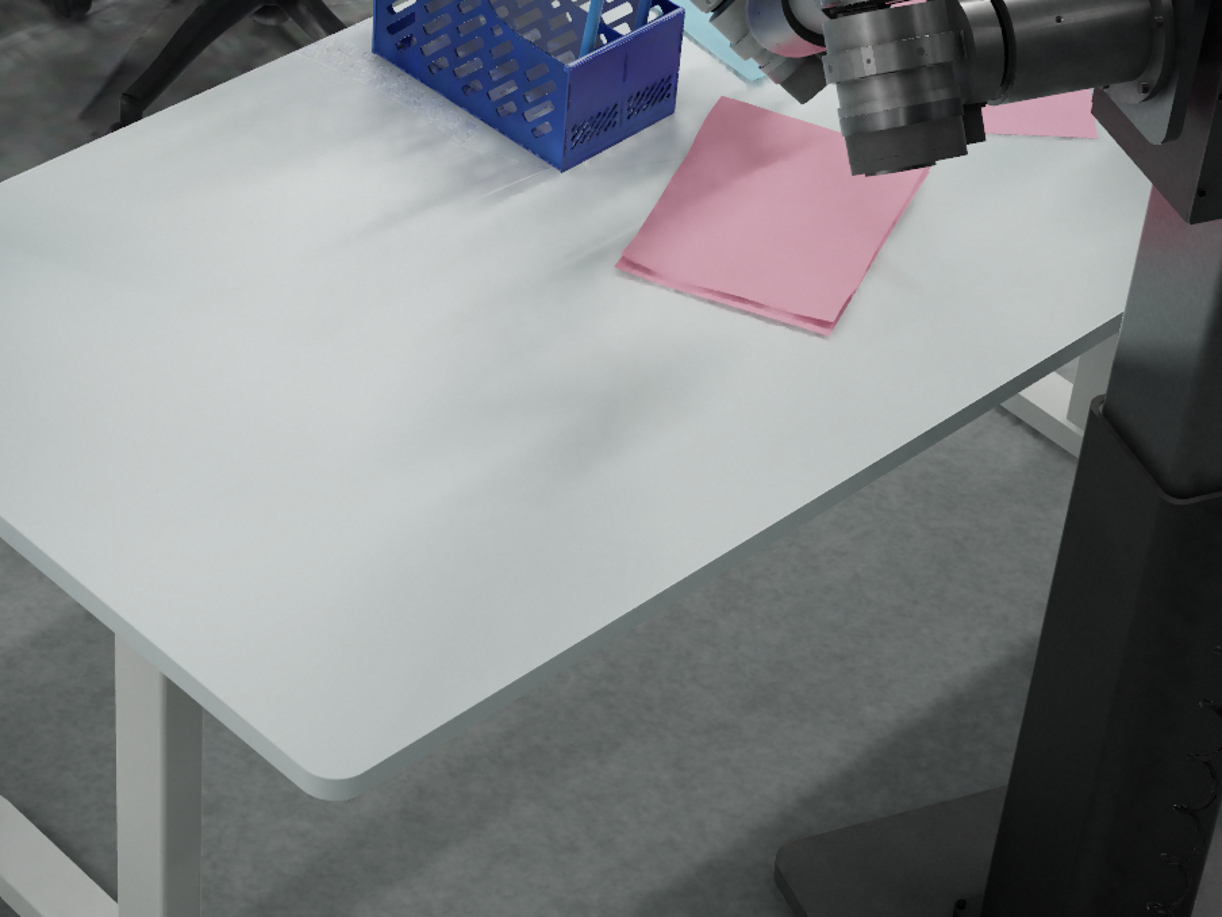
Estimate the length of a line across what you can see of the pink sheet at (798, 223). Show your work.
Physical span ≈ 21.7 cm
Endpoints: (676, 171), (873, 256)
Apparent span = √((873 - 676)² + (256 - 171)²) = 215 px
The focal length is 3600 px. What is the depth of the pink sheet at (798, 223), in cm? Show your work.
Depth = focal length × physical span / apparent span = 3600 × 21.7 / 215 = 363.3 cm
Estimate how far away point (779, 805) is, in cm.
391.4
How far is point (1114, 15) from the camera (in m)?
2.830
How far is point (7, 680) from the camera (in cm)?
394.4
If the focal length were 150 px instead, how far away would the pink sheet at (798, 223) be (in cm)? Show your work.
Depth = focal length × physical span / apparent span = 150 × 21.7 / 215 = 15.1 cm
